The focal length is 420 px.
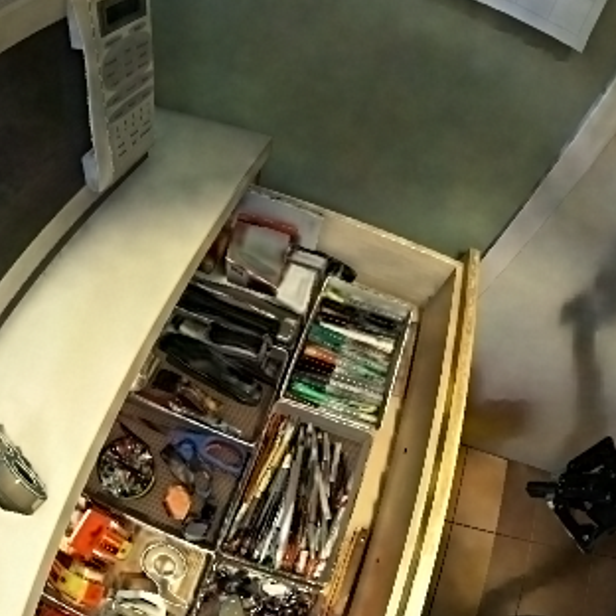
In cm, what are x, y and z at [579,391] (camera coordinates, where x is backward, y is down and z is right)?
(-92.1, 20.8, 70.3)

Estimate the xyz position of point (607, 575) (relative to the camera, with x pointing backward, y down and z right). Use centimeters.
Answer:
(-117.8, 108.2, 124.2)

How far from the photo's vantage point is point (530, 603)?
3.632ft

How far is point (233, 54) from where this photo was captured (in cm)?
52.7

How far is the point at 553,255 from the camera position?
0.642 metres

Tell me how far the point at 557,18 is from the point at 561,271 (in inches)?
17.84

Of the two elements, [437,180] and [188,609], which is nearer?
[188,609]

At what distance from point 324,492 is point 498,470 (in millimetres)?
1144

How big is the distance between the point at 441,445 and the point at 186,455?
337mm

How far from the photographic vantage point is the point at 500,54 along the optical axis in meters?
0.412

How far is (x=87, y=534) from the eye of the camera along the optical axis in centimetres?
39.5

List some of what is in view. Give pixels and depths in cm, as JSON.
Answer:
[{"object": "white microwave", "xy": [0, 188], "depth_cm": 30.8}, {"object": "open wooden drawer", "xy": [409, 520], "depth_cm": 43.7}, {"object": "clear tape pack", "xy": [14, 482], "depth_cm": 27.1}]

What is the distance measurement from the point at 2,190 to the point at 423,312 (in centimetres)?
67.5

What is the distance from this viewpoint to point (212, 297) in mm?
612

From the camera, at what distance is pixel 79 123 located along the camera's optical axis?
37.7 centimetres

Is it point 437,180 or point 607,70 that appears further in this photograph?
point 437,180

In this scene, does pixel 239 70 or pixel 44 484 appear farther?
pixel 239 70

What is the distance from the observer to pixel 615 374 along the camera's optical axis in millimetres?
815
